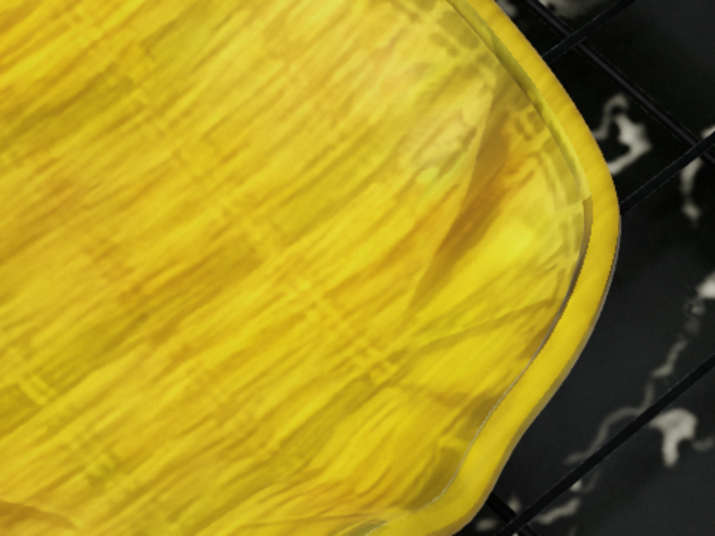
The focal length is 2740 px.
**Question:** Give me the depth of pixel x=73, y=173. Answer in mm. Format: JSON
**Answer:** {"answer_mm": 520}

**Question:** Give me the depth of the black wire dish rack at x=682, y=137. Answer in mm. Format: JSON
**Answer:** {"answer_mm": 559}

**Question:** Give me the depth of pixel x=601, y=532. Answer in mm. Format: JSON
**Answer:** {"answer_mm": 521}

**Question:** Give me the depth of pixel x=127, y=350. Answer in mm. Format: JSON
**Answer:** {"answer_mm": 499}

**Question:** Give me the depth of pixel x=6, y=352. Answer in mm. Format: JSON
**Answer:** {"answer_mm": 496}

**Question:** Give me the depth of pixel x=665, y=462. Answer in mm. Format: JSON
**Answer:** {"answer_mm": 533}

